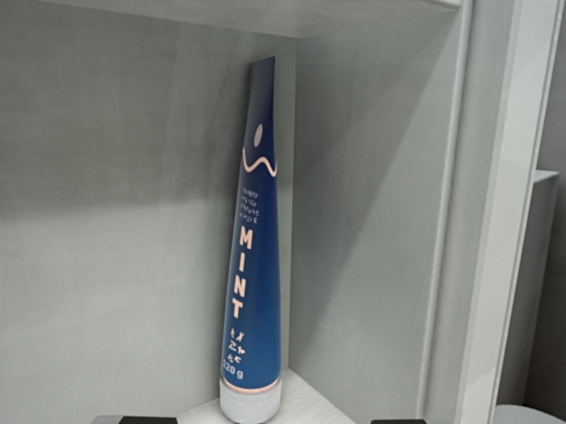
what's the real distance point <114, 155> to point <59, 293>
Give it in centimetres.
6.4cm
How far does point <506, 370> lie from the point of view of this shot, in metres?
0.218m
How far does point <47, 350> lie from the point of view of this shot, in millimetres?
183mm
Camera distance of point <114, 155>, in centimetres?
18.2cm
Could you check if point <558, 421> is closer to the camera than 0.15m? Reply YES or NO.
NO
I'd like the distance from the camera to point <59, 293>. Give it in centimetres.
18.1cm
